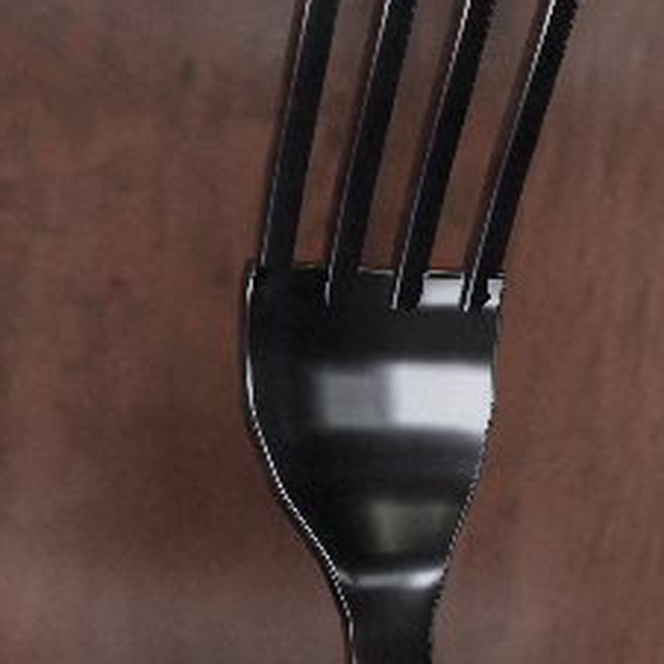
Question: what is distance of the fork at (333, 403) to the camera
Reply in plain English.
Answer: Around 0.093 m.

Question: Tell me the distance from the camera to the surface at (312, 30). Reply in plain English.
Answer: Roughly 0.080 m.

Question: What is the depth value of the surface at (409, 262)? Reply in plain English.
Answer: The depth is 0.094 m.

